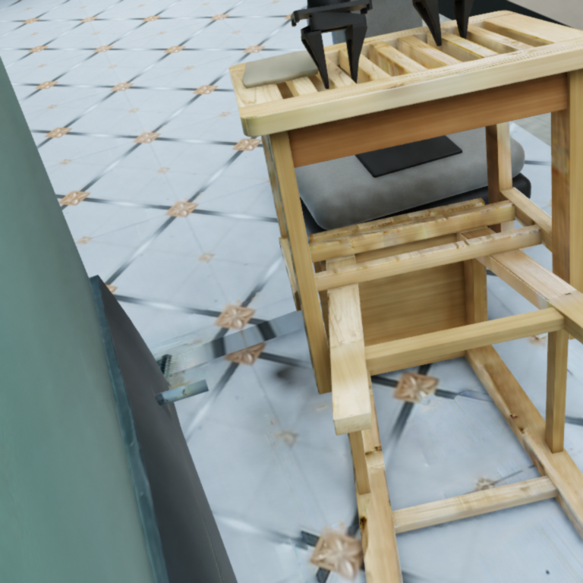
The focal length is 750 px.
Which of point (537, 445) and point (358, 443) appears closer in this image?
point (358, 443)

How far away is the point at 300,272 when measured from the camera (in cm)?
101.7

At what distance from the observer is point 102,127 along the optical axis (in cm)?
246.0

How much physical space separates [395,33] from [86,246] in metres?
0.996

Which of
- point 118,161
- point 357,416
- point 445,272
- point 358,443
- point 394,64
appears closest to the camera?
point 357,416

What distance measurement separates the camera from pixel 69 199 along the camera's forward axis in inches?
82.32

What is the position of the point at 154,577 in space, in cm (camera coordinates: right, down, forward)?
(-14.7, 30.7, 80.0)

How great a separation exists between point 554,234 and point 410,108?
0.318 m

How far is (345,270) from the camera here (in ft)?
3.729

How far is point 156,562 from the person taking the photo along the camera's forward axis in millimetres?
815

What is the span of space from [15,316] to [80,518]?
5.88 inches

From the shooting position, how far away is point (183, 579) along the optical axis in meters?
0.842

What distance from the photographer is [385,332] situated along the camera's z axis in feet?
4.646

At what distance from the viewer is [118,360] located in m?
1.102

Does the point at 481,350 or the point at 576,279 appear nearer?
the point at 576,279

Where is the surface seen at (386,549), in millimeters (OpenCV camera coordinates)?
(141, 383, 1107)

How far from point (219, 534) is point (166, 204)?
102.3cm
